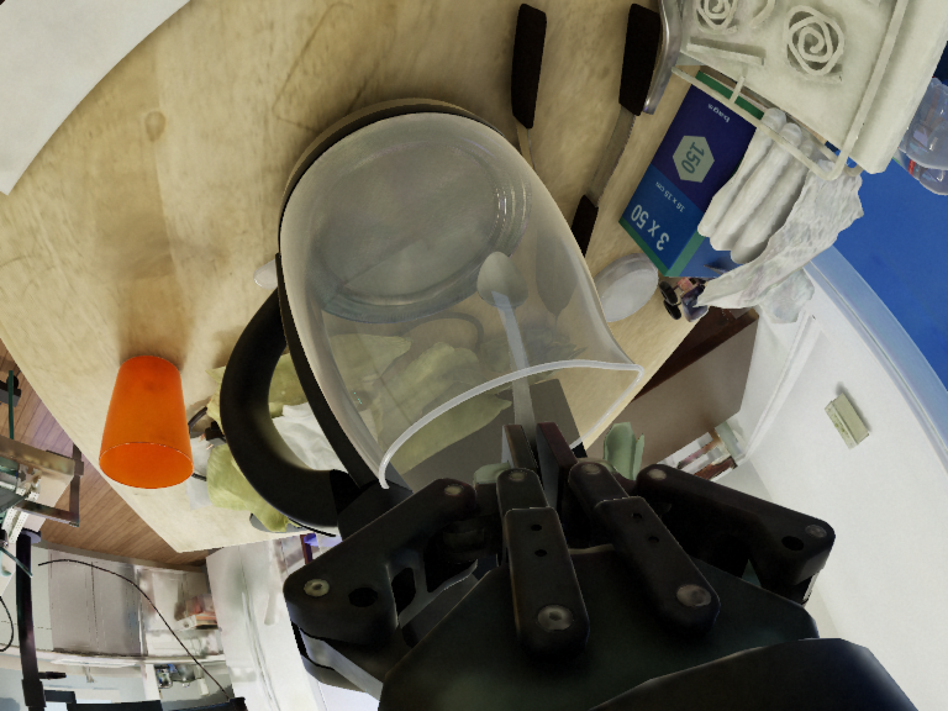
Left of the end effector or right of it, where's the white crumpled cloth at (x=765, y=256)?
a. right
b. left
a

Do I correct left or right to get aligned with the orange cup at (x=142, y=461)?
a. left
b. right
a

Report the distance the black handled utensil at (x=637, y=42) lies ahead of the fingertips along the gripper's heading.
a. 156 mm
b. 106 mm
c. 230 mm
b

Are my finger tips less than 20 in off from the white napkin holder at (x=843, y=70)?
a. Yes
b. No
a

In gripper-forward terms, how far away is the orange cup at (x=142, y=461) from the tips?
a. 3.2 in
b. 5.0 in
b

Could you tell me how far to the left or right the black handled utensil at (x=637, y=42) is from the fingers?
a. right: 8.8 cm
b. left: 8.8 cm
a

